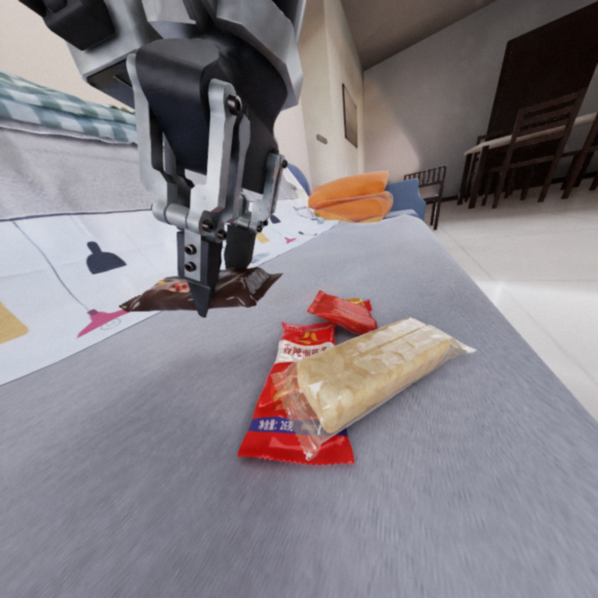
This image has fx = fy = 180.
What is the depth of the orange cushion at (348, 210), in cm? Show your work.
Physical span ≈ 43.5 cm
Edge pixels: (316, 216), (392, 204)
Span in pixels = √((392 − 316)² + (216 − 204)²) = 77 px
Distance from the camera = focal length × physical span ÷ span in pixels = 180 × 43.5 ÷ 77 = 101.7 cm
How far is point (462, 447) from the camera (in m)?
0.089
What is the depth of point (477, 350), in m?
0.138
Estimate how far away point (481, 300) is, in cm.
20.3
